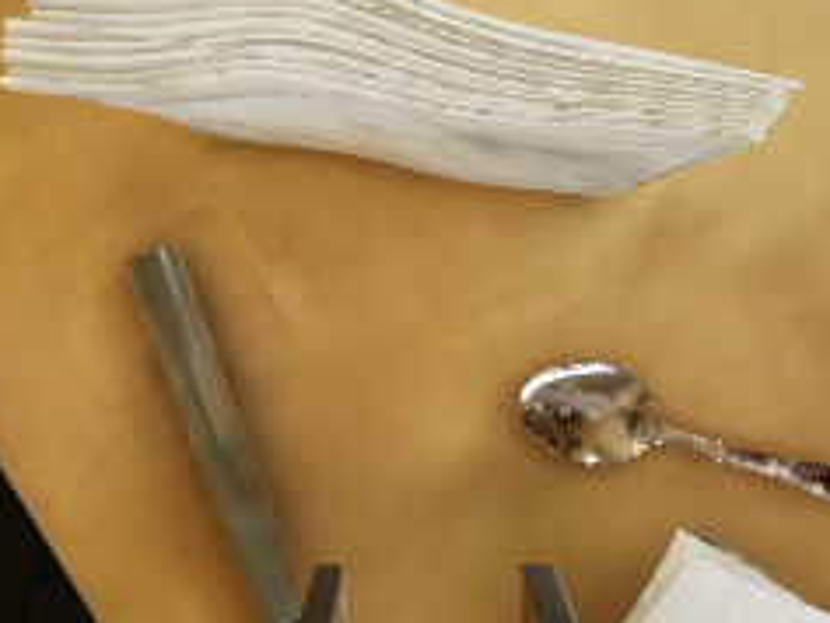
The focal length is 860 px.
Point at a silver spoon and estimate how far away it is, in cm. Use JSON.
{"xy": [628, 418], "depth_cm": 36.0}
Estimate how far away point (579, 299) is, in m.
0.355
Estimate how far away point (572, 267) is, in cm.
35.3
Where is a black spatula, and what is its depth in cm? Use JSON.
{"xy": [225, 435], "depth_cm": 33.8}
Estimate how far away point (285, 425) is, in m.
0.363
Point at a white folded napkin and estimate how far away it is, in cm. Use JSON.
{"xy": [40, 64], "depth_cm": 18.3}
